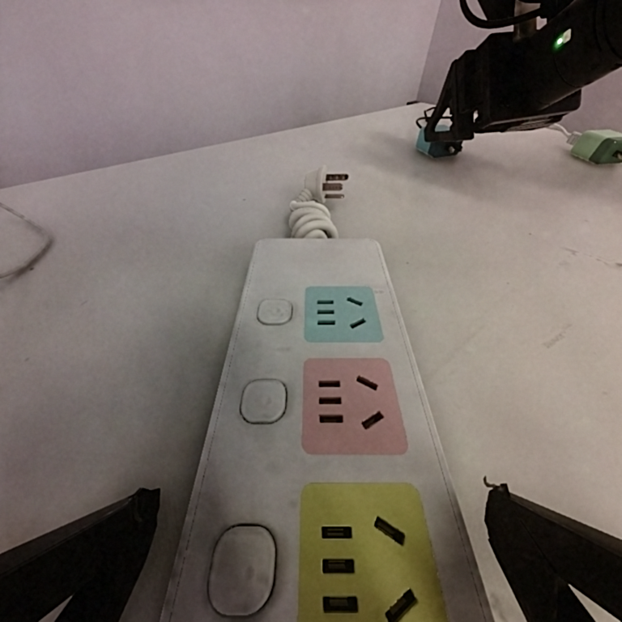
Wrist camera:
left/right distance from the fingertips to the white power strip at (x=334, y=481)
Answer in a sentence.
It comes to 0.5 cm right.
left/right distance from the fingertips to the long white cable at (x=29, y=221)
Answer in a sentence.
It comes to 24.1 cm left.
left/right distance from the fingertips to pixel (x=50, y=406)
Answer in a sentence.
It comes to 12.6 cm left.
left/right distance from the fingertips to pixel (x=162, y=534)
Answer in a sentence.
It comes to 5.5 cm left.
